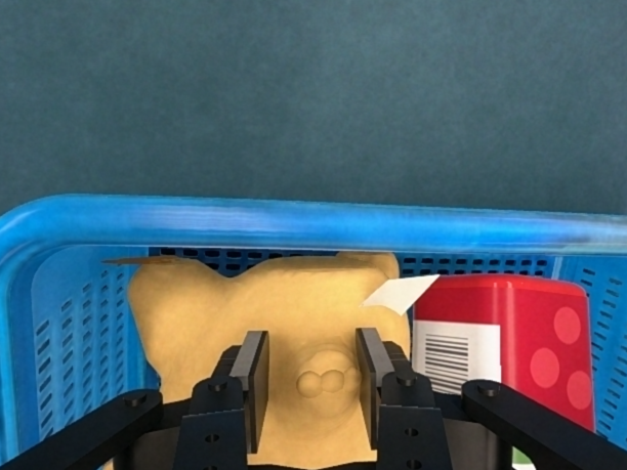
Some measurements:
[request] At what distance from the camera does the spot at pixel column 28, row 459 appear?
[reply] approximately 8.6 cm
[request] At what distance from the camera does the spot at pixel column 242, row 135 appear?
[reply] approximately 24.5 cm
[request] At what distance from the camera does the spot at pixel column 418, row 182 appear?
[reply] approximately 27.4 cm
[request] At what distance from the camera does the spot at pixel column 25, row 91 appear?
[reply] approximately 21.9 cm
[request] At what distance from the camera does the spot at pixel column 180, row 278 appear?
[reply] approximately 18.4 cm
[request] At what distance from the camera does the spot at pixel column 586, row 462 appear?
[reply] approximately 8.1 cm
